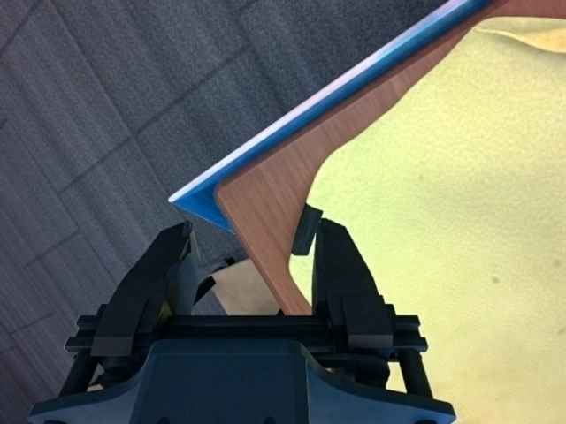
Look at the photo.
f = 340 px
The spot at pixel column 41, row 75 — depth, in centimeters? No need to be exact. 118 cm
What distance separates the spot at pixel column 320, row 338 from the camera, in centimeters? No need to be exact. 9 cm
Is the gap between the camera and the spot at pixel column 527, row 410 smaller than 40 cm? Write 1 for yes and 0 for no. 1
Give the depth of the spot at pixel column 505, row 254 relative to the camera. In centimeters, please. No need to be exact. 24 cm
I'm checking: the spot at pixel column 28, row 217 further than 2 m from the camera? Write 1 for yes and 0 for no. 0
